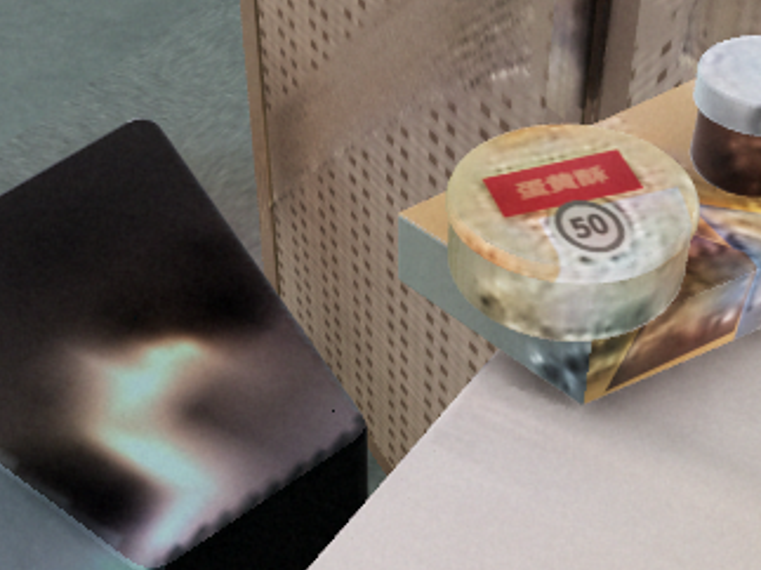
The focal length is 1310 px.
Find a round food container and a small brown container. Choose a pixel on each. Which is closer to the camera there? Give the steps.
Round food container: at (517, 246), depth ~ 34.3 cm
Small brown container: at (712, 149), depth ~ 39.6 cm
Compare the depths: 34.3 < 39.6
Closer to the camera: round food container
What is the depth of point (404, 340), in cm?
109.2
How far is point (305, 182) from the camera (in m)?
1.183
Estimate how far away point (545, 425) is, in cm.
37.3
